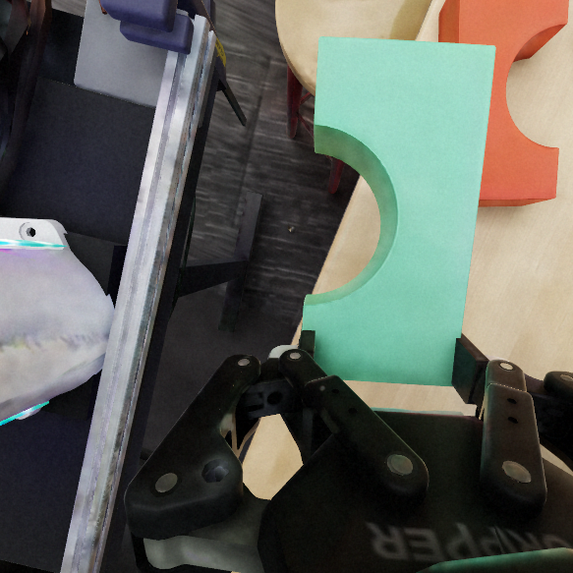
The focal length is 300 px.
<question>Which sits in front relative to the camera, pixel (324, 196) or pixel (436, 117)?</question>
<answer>pixel (436, 117)</answer>
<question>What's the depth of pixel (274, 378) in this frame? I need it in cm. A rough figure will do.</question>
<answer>11 cm</answer>
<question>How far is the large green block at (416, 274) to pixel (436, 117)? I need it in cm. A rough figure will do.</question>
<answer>7 cm</answer>
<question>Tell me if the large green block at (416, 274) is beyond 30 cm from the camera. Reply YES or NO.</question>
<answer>NO</answer>
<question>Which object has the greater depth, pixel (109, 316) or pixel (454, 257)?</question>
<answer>pixel (109, 316)</answer>
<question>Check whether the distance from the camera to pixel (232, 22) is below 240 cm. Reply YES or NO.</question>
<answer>YES</answer>
